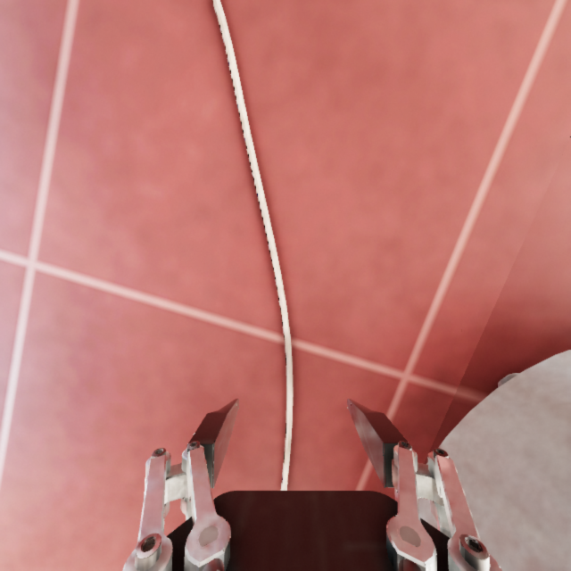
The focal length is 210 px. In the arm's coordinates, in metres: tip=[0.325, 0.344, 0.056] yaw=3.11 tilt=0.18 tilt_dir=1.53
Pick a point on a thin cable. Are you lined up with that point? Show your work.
Thin cable: pixel (288, 437)
Spot straight below the gripper: (291, 365)
Error right in the image: about -0.003 m
Error up in the image: about -0.081 m
Image right, in the arm's axes = (cos(yaw), sin(yaw)) = (cos(3.11), sin(3.11)) = (-1.000, 0.032)
Image up, in the arm's axes = (-sin(yaw), cos(yaw)) = (-0.032, -1.000)
Move = error right * image right + error up * image up = -0.003 * (-1.000, 0.032) + (-0.081) * (-0.032, -1.000) = (0.006, 0.081) m
Goal = tip + move = (0.325, 0.344) + (0.006, 0.081) = (0.331, 0.425) m
Length of the move = sqrt(0.006^2 + 0.081^2) = 0.081 m
Lined up (within 0.02 m)? 0.081 >= 0.02, so no
